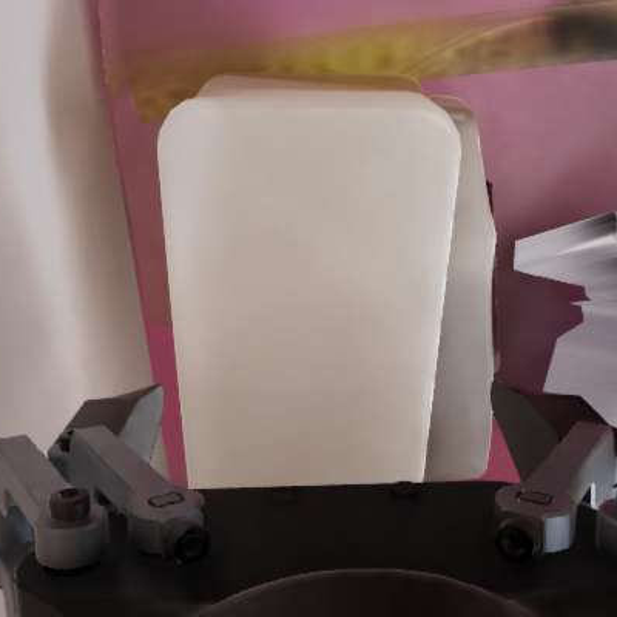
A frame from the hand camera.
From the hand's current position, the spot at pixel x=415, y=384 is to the right.
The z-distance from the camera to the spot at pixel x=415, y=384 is 25.8 centimetres.
